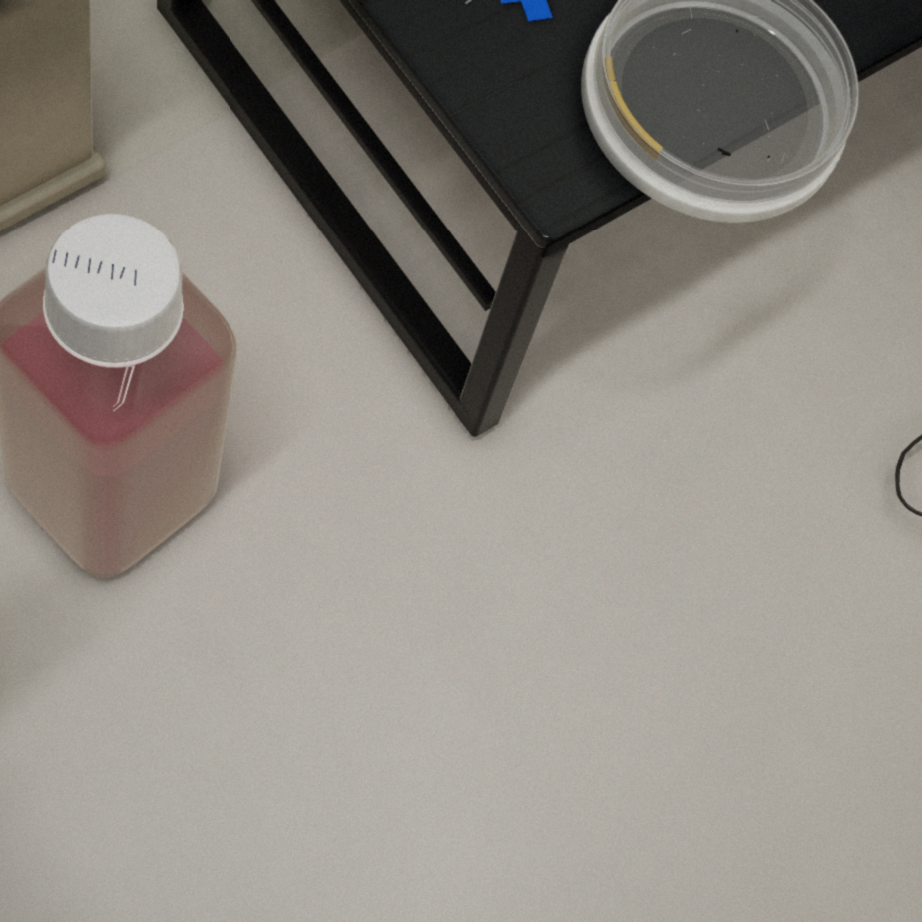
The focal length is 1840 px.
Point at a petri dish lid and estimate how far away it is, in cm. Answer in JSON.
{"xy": [697, 88], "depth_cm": 61.0}
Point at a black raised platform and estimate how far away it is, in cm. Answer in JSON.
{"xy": [506, 116], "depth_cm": 61.8}
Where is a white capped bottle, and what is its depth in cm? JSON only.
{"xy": [72, 387], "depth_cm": 56.8}
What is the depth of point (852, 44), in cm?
65.5
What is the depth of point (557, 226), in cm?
60.4
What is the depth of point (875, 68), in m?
0.658
